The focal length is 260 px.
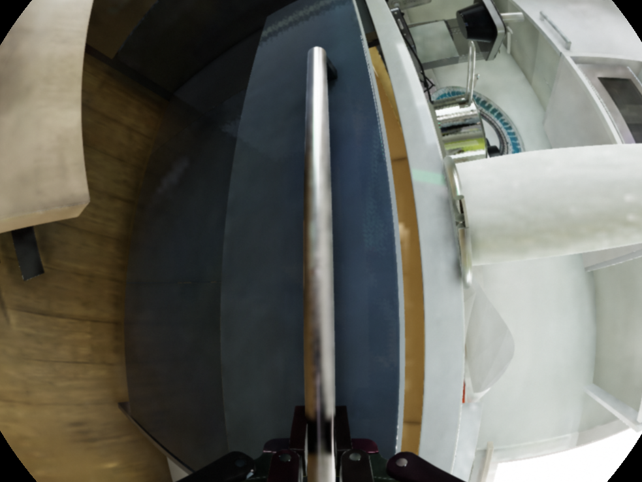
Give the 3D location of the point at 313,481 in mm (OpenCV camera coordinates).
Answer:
(-4, 129, 96)

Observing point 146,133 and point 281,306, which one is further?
point 146,133

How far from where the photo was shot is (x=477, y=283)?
1.316 feet

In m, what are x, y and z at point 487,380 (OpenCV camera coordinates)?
(0.324, 0.272, 0.380)

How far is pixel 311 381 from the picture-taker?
11.2cm

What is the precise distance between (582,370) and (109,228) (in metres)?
1.645

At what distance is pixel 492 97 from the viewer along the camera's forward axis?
0.797 metres

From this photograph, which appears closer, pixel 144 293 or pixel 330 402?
pixel 330 402

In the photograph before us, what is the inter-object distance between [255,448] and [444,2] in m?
1.644

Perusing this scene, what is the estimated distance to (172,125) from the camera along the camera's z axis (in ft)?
2.096

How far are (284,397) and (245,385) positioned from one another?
3.8cm

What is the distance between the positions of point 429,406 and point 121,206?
0.963 m

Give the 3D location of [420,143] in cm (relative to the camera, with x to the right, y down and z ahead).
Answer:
(10.7, -10.4, 24.8)

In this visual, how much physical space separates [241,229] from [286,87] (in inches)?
5.76

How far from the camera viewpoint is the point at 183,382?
380mm

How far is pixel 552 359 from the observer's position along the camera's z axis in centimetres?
53.7

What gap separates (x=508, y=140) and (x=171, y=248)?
109.8 cm

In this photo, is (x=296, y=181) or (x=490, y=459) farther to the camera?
(x=490, y=459)

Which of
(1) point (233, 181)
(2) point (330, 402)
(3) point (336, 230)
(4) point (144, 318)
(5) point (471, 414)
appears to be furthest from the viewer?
(4) point (144, 318)

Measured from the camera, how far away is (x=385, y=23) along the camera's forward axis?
0.313 m

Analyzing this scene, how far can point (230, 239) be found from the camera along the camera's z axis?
211mm

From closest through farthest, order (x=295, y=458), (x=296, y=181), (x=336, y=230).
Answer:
(x=295, y=458), (x=336, y=230), (x=296, y=181)

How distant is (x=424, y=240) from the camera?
0.747 ft
